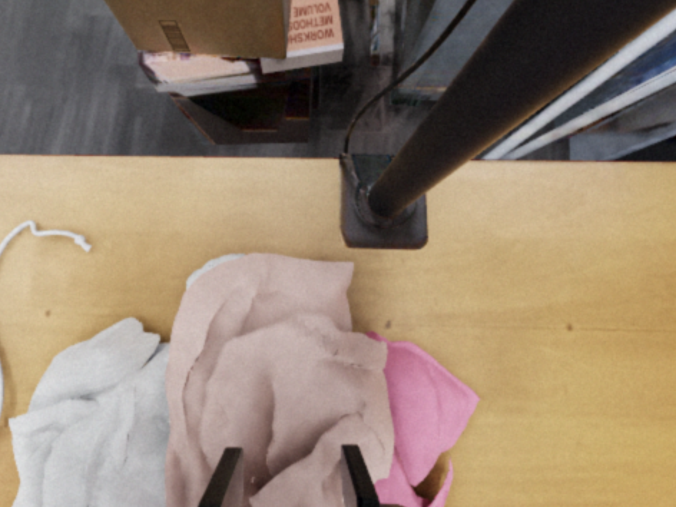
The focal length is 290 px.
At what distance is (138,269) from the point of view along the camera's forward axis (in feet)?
0.77

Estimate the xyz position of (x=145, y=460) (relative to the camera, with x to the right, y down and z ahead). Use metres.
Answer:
(-0.129, 0.138, 0.175)

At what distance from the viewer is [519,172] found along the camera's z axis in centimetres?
29.8

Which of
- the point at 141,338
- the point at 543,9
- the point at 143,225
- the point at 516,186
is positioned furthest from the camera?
the point at 516,186

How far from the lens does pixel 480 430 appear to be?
0.26m

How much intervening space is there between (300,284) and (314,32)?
0.67m

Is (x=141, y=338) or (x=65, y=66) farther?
(x=65, y=66)

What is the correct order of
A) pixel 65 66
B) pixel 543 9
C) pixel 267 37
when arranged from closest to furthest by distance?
pixel 543 9
pixel 267 37
pixel 65 66

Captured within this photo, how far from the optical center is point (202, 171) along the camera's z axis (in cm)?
25.3

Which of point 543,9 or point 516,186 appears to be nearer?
point 543,9

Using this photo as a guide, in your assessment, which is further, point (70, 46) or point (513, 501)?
point (70, 46)

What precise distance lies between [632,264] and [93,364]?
448 mm

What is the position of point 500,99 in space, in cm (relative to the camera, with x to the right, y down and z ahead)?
(5.5, -5.4, 11.3)

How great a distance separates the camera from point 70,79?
1082 millimetres

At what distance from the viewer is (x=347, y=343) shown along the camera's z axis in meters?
0.19

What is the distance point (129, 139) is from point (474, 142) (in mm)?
1388

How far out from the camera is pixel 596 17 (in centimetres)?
8.3

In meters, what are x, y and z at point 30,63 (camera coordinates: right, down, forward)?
(-1.323, -0.814, 1.065)

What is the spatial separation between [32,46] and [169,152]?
0.80 meters

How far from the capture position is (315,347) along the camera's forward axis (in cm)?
17.6

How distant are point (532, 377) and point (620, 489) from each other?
0.350 ft

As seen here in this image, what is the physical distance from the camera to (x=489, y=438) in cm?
26.2

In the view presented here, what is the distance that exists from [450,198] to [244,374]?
0.753 ft
